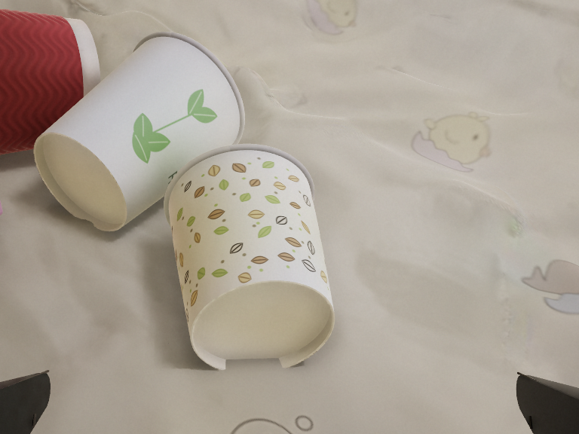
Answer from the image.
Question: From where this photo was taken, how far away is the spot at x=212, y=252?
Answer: Approximately 23.8 cm.

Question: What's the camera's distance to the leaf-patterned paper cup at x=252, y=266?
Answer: Approximately 22.9 cm.

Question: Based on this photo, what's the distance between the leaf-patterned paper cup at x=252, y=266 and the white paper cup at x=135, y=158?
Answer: Approximately 8.6 cm.

